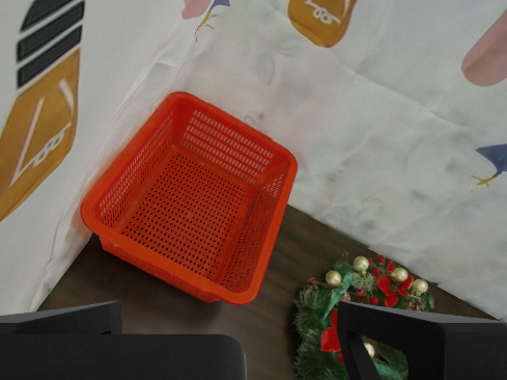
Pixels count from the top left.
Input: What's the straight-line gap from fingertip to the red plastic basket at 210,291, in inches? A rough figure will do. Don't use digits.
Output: Fourteen inches
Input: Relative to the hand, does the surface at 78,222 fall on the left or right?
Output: Left
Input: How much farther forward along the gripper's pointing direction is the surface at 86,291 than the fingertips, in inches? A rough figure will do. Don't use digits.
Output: Fifteen inches
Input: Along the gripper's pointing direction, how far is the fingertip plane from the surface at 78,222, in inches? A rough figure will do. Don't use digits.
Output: Fifteen inches
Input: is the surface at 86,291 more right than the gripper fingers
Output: No
